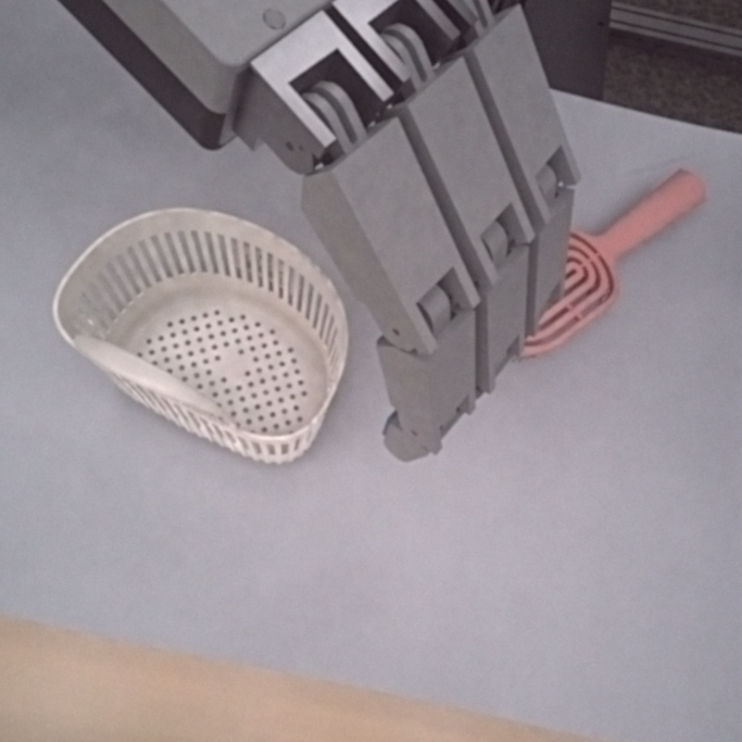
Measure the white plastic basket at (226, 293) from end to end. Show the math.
Real size ~ 17.2 cm
Edges: (84, 252), (335, 389)
Apparent size = sqrt((335 - 84)**2 + (389 - 252)**2) = 286 px
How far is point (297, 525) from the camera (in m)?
0.41
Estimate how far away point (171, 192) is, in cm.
46.7
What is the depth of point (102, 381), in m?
0.42
